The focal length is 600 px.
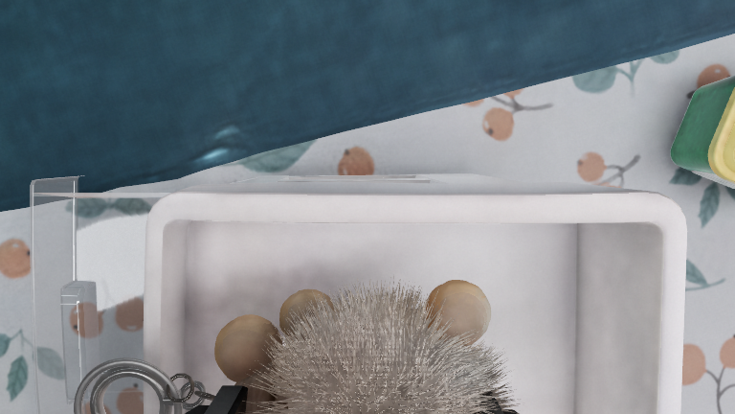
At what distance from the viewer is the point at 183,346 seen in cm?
21.2

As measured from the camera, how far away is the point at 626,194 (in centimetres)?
16.1

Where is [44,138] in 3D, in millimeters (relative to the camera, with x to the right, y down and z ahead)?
(-210, -45, 392)

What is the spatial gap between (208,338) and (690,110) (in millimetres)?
345

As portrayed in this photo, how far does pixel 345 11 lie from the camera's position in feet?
1.291

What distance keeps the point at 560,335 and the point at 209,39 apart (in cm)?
28.9

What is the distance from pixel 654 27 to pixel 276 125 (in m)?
0.261

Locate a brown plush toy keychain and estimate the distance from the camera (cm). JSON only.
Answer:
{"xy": [397, 353], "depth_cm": 13.2}

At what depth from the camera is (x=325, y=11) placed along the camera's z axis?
39.3cm

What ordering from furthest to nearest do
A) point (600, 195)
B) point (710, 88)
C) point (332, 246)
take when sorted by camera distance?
1. point (710, 88)
2. point (332, 246)
3. point (600, 195)

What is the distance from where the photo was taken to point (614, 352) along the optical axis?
18.9 centimetres

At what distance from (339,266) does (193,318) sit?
55 millimetres

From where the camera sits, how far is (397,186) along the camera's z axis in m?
0.202

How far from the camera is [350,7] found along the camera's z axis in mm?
393

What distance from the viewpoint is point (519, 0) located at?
0.398 m

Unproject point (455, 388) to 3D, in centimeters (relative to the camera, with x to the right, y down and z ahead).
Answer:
(1.9, 3.9, 12.9)

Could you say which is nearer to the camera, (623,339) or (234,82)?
(623,339)

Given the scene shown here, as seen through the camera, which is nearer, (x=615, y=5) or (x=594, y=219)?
(x=594, y=219)
